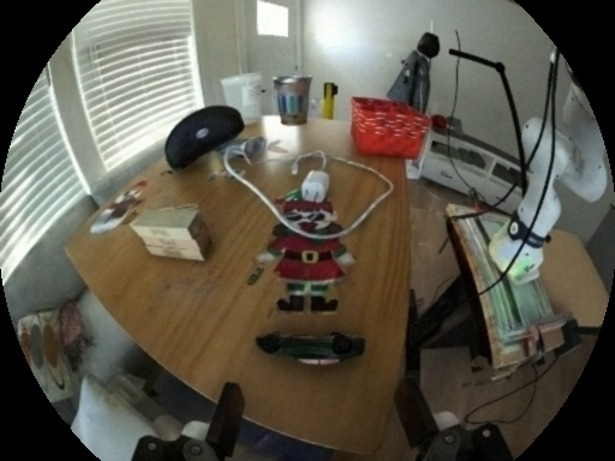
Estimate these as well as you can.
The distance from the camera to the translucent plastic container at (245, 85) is 42.7cm.
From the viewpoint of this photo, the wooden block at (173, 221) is 16.6cm away.
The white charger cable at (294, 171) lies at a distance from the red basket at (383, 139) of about 16.8cm.
